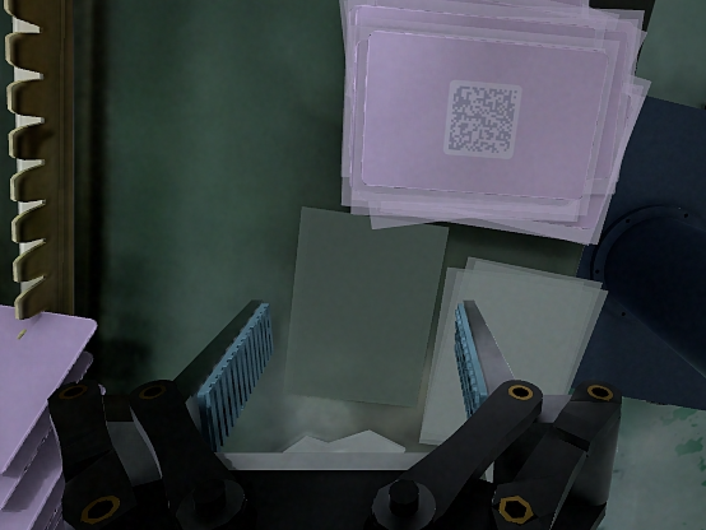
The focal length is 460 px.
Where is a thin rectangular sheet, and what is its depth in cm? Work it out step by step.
Pixel: (365, 325)
Endpoints: (291, 299), (433, 315)
Apparent size = √((433 − 291)² + (315 − 299)²) = 143 px
Actual size ≈ 6.4 cm
Distance = focal length × actual size / apparent size = 460 × 6.4 / 143 = 20.6 cm
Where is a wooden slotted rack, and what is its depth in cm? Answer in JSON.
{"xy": [50, 83], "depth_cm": 15.0}
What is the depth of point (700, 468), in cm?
119.0
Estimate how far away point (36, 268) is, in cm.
15.8
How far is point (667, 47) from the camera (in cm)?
90.5
